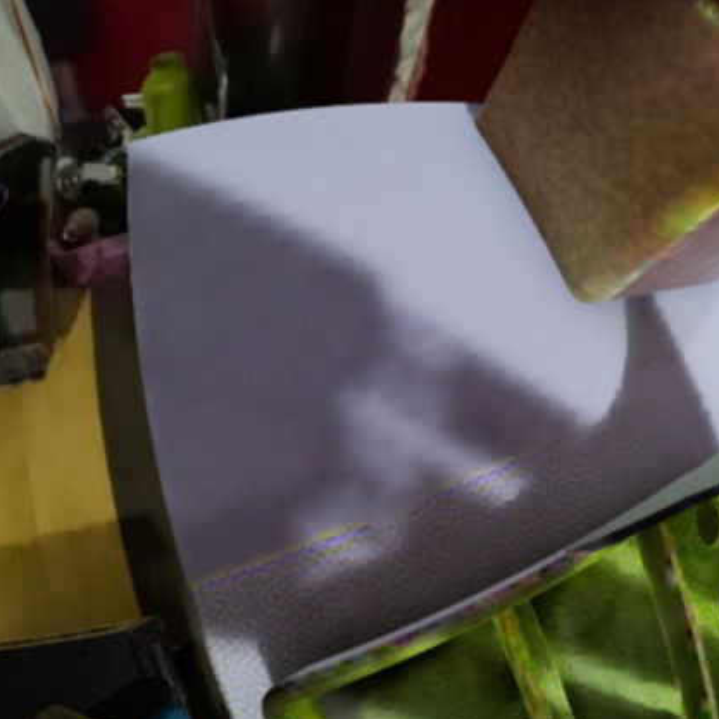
Operator: What depth does the camera see the brown holder near (628, 56) at, in m? Leave out the unit.
Robot: 0.11
Operator: Estimate the distance that separates the brown holder near (628, 56) and the spot at pixel (338, 523). Answer in m. Leave out the unit.
Robot: 0.17
Operator: Of the spot at pixel (311, 550) and the spot at pixel (512, 164), which has the smaller depth?
Robot: spot at pixel (311, 550)
Operator: What distance separates the spot at pixel (475, 307) from the camera, in m? Leave out the unit.
Robot: 0.17
Operator: Tell me the distance from the camera to the spot at pixel (335, 359). Answer in m. Leave out the unit.
Robot: 0.15
